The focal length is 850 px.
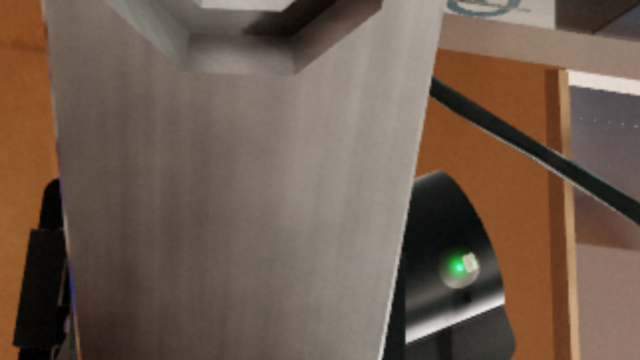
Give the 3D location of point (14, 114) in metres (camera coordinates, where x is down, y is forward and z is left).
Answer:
(-0.076, 0.968, 0.358)

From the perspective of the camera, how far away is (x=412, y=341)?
1.053 ft

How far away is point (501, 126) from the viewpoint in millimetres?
239

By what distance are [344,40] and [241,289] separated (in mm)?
20

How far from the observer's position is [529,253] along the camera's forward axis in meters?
1.070

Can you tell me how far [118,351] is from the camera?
2.42 inches

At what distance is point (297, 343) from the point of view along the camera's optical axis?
62mm

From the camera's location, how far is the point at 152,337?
0.200 feet

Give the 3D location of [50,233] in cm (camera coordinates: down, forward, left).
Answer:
(1.5, 22.9, 7.4)

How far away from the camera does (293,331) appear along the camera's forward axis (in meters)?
0.061

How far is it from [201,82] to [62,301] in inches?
6.69

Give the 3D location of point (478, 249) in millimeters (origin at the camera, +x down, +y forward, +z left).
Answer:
(24, 312, -55)

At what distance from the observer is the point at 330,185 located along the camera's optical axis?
53mm

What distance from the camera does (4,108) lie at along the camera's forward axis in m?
0.967
